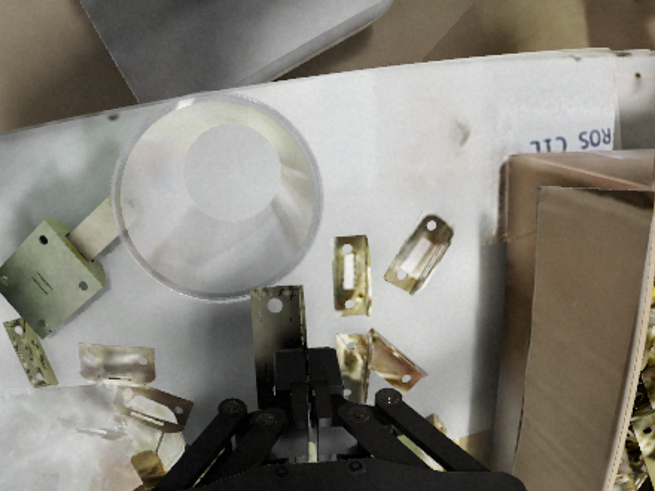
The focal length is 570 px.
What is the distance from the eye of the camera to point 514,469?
24.1cm

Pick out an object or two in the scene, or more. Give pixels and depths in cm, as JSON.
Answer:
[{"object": "clear plastic cup", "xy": [179, 185], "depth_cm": 24.2}, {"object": "keeper plate", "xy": [346, 265], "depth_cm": 26.7}, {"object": "square metal plate", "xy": [46, 287], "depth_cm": 24.1}]

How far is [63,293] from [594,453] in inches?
9.15

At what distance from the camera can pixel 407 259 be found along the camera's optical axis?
26.9 centimetres

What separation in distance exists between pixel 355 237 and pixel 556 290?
0.10 meters

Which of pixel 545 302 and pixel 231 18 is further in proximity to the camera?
pixel 231 18

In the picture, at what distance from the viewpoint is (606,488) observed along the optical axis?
0.576ft

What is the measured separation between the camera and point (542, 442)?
0.22m

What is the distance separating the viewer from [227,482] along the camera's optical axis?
117 millimetres

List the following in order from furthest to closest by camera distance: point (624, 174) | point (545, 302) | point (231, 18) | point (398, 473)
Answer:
point (231, 18), point (545, 302), point (624, 174), point (398, 473)

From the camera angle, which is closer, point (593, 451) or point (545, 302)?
point (593, 451)

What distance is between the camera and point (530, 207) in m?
0.24

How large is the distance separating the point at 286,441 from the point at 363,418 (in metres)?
0.02

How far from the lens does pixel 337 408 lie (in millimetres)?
147

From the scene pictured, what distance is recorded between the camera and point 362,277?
0.27m

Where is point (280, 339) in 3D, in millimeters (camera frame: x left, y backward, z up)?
(15, -178, -30)

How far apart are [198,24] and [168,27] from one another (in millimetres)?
49

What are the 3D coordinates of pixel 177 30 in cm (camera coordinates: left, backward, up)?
(24.1, -84.9, 34.5)
